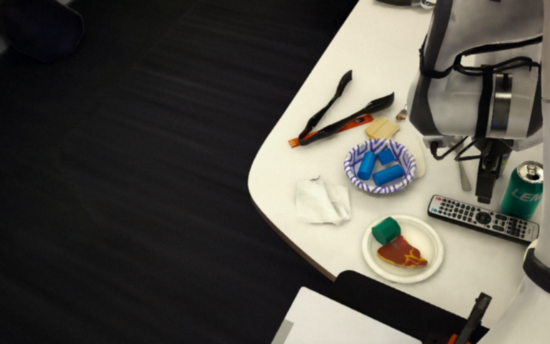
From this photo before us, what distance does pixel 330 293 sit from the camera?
78.4 cm

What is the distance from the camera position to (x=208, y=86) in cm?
255.3

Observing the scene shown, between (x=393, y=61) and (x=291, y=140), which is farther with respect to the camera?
(x=393, y=61)

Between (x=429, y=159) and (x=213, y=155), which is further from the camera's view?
(x=213, y=155)

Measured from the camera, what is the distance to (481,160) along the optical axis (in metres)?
0.862

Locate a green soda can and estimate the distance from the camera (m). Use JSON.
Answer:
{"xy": [518, 189], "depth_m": 0.931}

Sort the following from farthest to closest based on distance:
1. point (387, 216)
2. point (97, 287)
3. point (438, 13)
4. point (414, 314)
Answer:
1. point (97, 287)
2. point (387, 216)
3. point (414, 314)
4. point (438, 13)

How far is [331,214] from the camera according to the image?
1039mm

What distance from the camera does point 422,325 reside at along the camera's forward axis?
29.06 inches

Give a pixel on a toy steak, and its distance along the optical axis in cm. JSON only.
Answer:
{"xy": [399, 252], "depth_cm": 96.4}

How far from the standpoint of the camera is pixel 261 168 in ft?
3.807

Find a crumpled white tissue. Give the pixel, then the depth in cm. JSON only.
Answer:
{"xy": [324, 201], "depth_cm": 104.6}

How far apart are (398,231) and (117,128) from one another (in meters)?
1.780

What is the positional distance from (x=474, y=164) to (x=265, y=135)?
1283 mm

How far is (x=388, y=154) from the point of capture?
1.114 meters

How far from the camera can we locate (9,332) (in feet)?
5.847

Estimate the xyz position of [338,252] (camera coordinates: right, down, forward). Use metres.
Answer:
(0.125, 0.159, 0.996)

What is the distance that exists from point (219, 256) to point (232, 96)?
907mm

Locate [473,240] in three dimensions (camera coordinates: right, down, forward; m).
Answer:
(0.387, 0.133, 0.983)

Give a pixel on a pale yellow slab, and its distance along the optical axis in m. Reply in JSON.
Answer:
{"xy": [382, 125], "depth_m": 1.197}

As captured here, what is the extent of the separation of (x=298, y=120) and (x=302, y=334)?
0.630 meters
